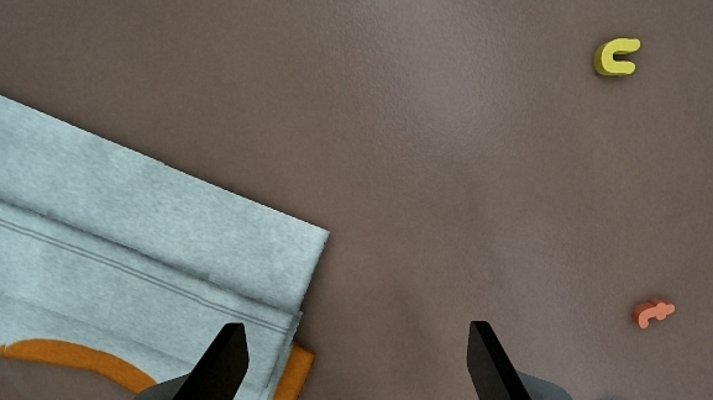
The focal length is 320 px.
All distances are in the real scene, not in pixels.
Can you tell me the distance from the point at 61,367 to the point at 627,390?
1.723 ft

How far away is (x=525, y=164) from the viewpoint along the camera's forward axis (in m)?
0.24

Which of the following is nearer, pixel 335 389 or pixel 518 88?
pixel 518 88

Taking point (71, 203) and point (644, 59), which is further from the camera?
point (71, 203)

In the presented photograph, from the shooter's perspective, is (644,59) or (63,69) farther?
(63,69)

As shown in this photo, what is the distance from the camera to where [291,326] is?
10.29 inches

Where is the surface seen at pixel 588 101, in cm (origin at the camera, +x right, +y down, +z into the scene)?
(17.3, -7.1, 23.1)

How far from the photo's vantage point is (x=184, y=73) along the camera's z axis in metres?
0.25

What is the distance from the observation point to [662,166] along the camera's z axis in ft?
0.77

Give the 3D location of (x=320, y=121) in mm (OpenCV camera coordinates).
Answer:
(-25, -57, 246)

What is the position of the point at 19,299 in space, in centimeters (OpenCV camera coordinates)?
(-26.8, 8.1, 26.7)

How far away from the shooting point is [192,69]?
0.24m

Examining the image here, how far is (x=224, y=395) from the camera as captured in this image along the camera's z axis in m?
0.10

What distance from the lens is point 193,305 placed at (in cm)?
26.0

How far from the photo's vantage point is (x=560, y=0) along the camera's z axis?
0.22 metres

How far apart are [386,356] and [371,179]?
161mm

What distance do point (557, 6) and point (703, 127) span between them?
0.14 meters

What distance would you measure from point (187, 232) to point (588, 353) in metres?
0.36

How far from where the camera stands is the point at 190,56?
0.24 meters

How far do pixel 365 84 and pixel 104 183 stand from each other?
211 millimetres

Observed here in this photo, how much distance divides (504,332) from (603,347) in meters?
0.09
